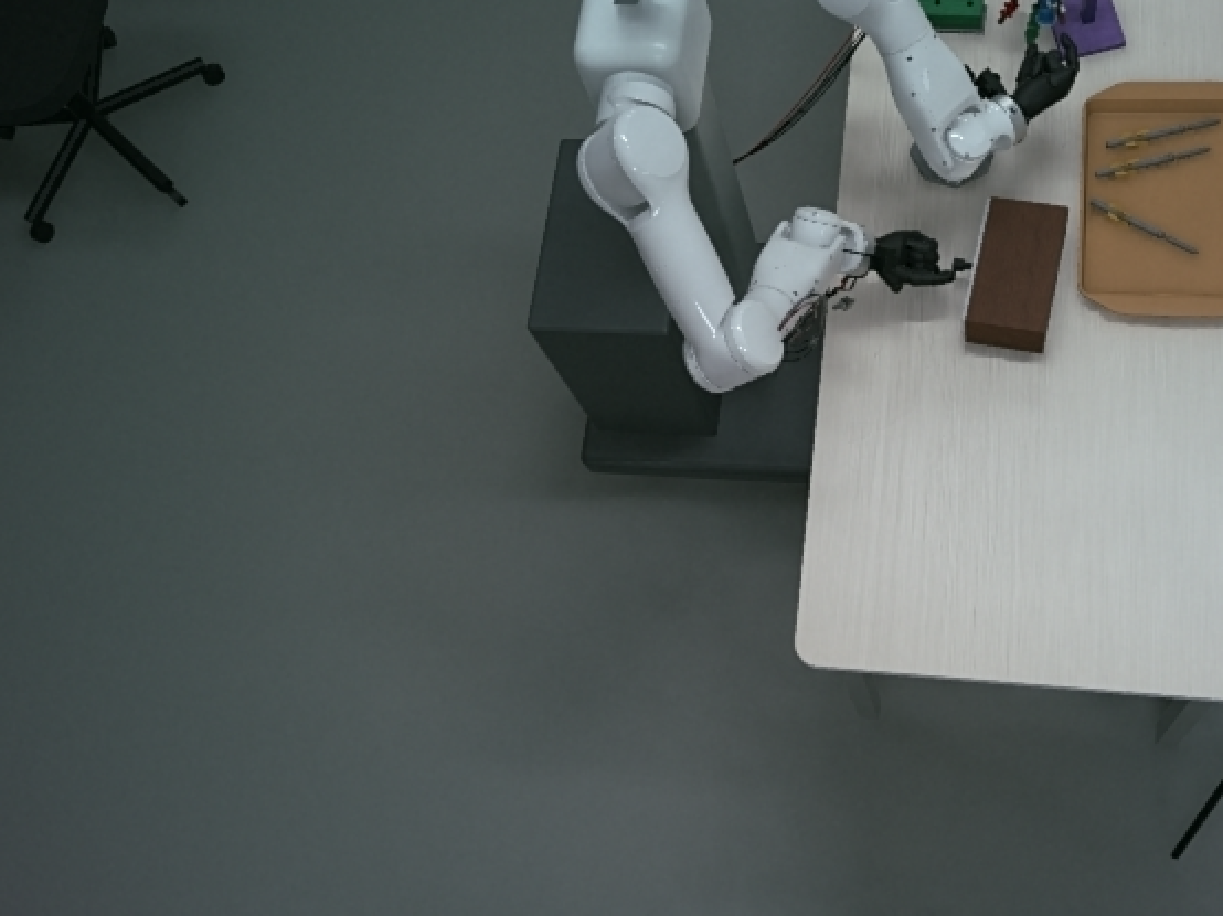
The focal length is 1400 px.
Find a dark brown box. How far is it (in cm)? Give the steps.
Pixel: (1027, 265)
Opposite edges: (990, 346), (1018, 200)
Apparent size = sqrt((1018 - 990)^2 + (346 - 200)^2) = 149 px
True size ≈ 23.7 cm
Depth = focal length * true size / apparent size = 1400 * 23.7 / 149 = 222.7 cm
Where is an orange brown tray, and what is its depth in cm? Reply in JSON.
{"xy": [1202, 193], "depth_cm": 226.4}
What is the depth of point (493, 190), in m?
3.39
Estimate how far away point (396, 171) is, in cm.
346.3
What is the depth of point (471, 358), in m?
3.24
